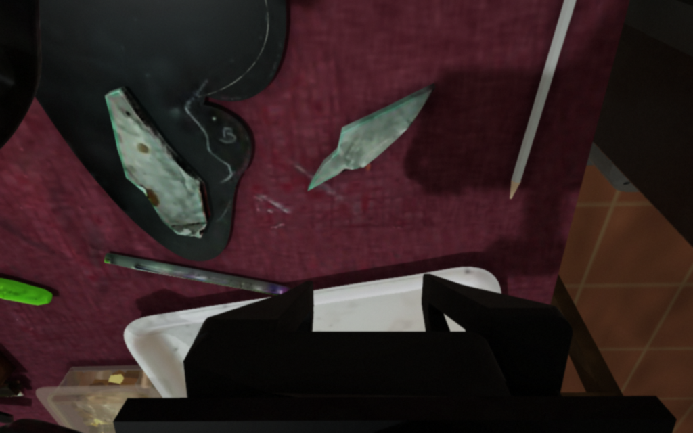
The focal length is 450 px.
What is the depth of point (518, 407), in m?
0.085
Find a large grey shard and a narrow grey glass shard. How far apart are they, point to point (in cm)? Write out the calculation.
Large grey shard: pixel (146, 160), depth ~ 27.2 cm
Narrow grey glass shard: pixel (356, 135), depth ~ 26.6 cm
Difference across the image ~ 12.8 cm
Depth difference = 27.2 - 26.6 = 0.6 cm
Distance = sqrt(difference across the image**2 + depth difference**2) = sqrt(12.8**2 + 0.6**2) = 12.8 cm
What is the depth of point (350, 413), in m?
0.083
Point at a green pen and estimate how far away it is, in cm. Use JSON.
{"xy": [43, 295], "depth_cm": 34.6}
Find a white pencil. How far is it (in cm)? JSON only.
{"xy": [522, 161], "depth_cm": 27.7}
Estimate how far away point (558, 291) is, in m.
1.167
